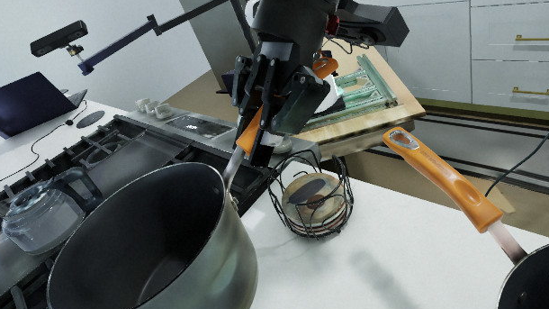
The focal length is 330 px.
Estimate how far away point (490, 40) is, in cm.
158.9
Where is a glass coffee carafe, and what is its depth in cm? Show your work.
Position in the image: (56, 204)
Edge pixels: (37, 182), (62, 242)
Size in pixels = sqrt((62 - 37)^2 + (242 - 182)^2) = 65 px
Real size: about 13.3 cm
Depth = focal length * real size / size in pixels = 330 * 13.3 / 65 = 67.5 cm
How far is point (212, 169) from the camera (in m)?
0.333
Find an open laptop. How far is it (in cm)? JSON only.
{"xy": [48, 104], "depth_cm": 134.6}
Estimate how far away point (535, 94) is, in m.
1.565
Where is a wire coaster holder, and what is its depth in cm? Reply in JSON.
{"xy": [322, 200], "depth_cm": 45.1}
